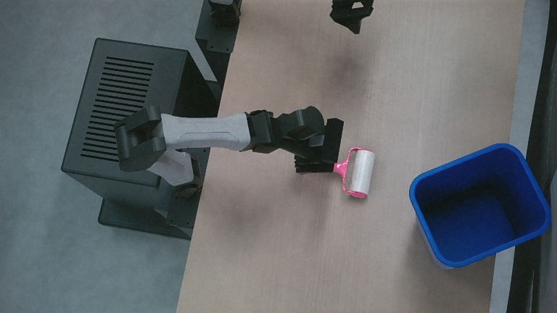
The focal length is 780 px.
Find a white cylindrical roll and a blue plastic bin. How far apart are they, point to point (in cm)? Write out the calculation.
White cylindrical roll: pixel (361, 186), depth ≈ 177.7 cm
Blue plastic bin: pixel (508, 196), depth ≈ 170.5 cm
Difference across the image ≈ 31.2 cm
Depth difference = 177.7 − 170.5 = 7.2 cm
Total distance = √(difference across the image² + depth difference²) = √(31.2² + 7.2²) = 32.0 cm
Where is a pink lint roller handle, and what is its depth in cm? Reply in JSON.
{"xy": [337, 167], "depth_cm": 179.2}
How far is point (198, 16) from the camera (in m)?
2.807
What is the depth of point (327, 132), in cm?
161.8
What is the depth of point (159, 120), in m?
1.467
